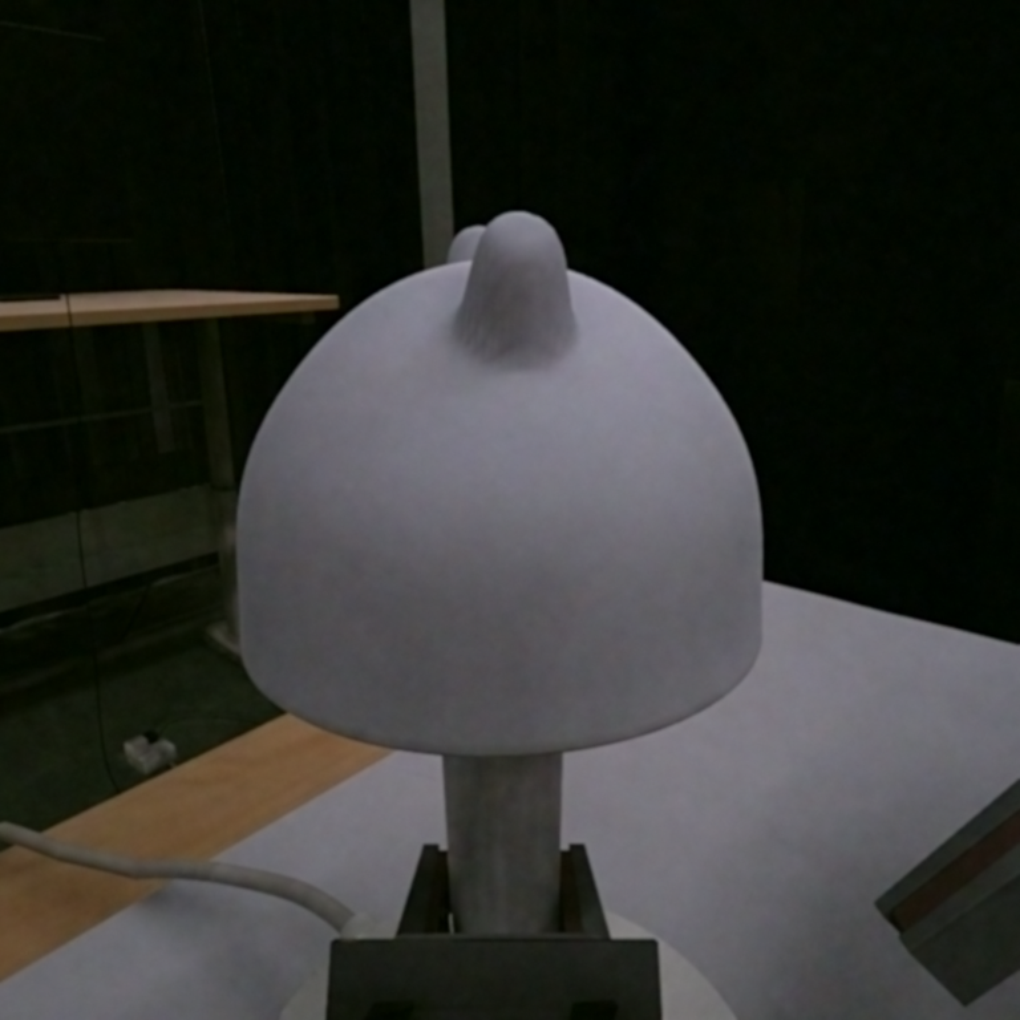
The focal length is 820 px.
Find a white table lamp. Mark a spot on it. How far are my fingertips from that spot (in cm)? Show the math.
Where the fingertips would meet: pixel (504, 890), depth ≈ 17.8 cm
White table lamp: pixel (521, 448), depth ≈ 10.1 cm
Forward = object depth − fingertip depth = 10.1 − 17.8 = -7.7 cm
Right of the fingertips ≈ 0.3 cm
Down from the fingertips ≈ -9.0 cm
Total distance = √(forward² + right² + down²) = √((-7.7)² + 0.3² + (-9.0)²) = 11.8 cm
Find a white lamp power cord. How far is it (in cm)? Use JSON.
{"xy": [205, 873], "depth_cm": 28.2}
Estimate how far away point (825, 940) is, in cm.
28.2
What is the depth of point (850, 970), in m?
0.27
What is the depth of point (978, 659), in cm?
47.3
